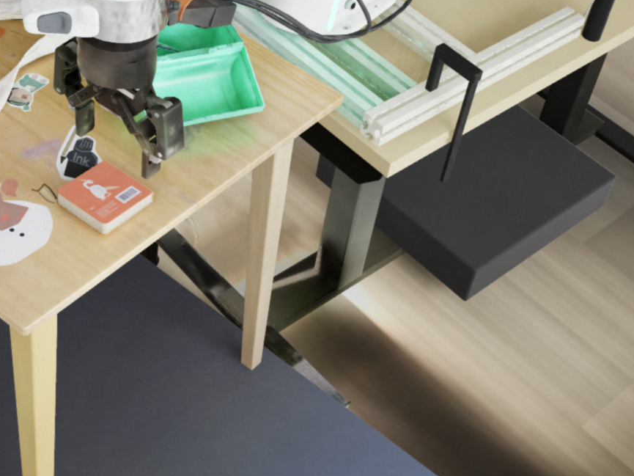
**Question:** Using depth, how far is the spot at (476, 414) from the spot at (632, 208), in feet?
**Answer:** 2.5

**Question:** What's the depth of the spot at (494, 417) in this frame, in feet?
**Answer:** 7.7

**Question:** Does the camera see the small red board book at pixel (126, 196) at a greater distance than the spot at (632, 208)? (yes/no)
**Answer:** No.

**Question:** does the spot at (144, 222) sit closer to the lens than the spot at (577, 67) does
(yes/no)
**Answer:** Yes.

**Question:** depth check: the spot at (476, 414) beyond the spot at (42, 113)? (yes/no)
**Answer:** Yes.

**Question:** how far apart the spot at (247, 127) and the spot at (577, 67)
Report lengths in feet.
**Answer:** 2.5

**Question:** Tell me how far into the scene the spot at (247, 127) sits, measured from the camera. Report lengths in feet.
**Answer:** 4.6

